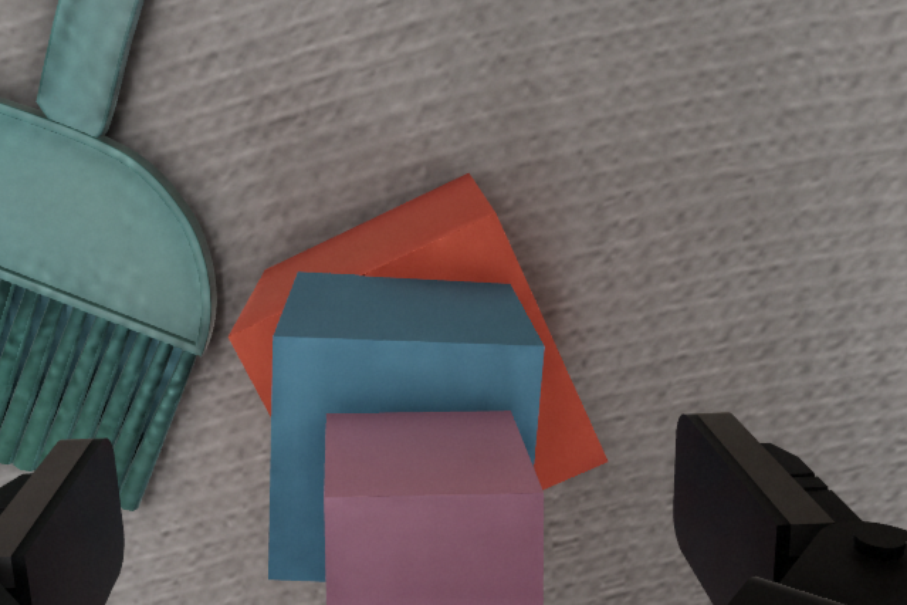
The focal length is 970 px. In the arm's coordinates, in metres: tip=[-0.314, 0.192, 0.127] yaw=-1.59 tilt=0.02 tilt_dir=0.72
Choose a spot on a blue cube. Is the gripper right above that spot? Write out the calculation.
Blue cube: at (347, 368)
Spot straight below the gripper: (394, 404)
Gap right in the image ≈ -0.008 m
Gap up in the image ≈ 0.008 m
Image right, in the arm's axes = (cos(yaw), sin(yaw)) = (cos(-1.59), sin(-1.59)) = (-0.019, -1.000)
Image up, in the arm's axes = (-sin(yaw), cos(yaw)) = (1.000, -0.019)
Move = gap right × image right + gap up × image up = -0.008 × (-0.019, -1.000) + 0.008 × (1.000, -0.019) = (0.008, 0.008) m
Goal = tip + move = (-0.314, 0.192) + (0.008, 0.008) = (-0.306, 0.200) m
Length of the move = √(0.008² + 0.008²) = 0.011 m
Lined up (within 0.02 m)? 0.011 < 0.02, so yes
